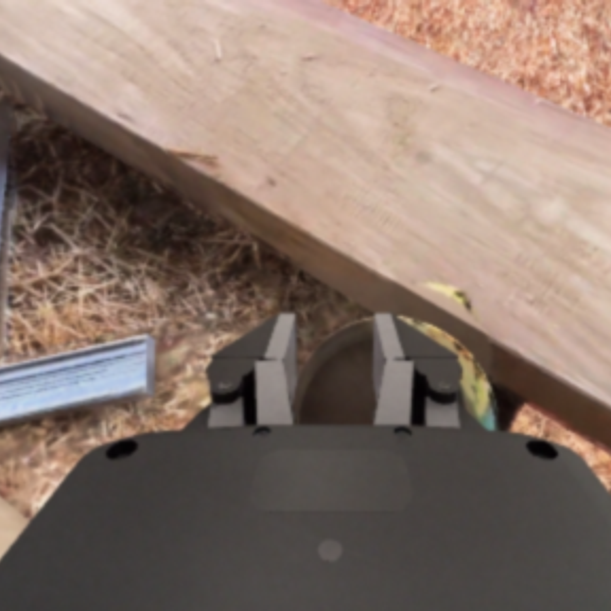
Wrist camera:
Depth to pixel x=365, y=380, please.
1: 0.217 metres 2: 0.428 metres
1
Depth to pixel x=427, y=225, please.
1: 0.172 metres 2: 0.250 metres
2
Depth to pixel x=539, y=230, please.
1: 1.054 metres 2: 0.249 metres 3: 0.512 metres
2
For pixel x=365, y=380, what's the left/right correction for the gripper?
0.016 metres to the right
Where does pixel x=539, y=230 sit, left or right, with respect to the gripper?
1: right 2: left
1
Determine the lateral and vertical displacement of the end effector required to align it with pixel x=427, y=225 in the tool frame.
1: 0.055 metres to the right and 0.029 metres down 2: 0.055 metres to the left and 0.029 metres down 3: 0.055 metres to the right and 0.029 metres up 4: 0.055 metres to the left and 0.029 metres up
3
